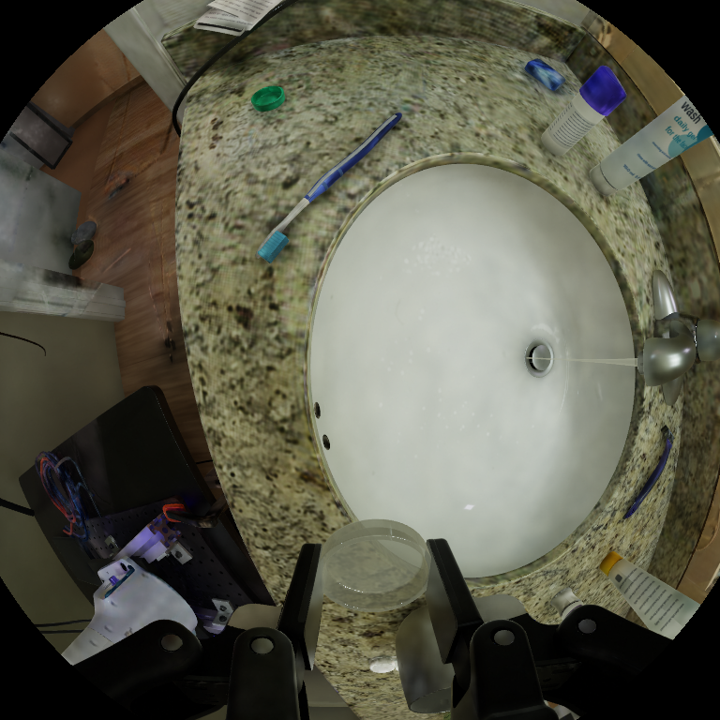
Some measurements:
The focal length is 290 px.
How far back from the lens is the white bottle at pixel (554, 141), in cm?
18.0 cm.

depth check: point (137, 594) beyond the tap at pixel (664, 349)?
Yes.

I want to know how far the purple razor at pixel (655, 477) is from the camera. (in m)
0.192 m.

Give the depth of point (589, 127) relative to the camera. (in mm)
140 mm.

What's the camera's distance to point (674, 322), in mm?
173 mm.

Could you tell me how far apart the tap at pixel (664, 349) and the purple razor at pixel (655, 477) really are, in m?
0.194 m.

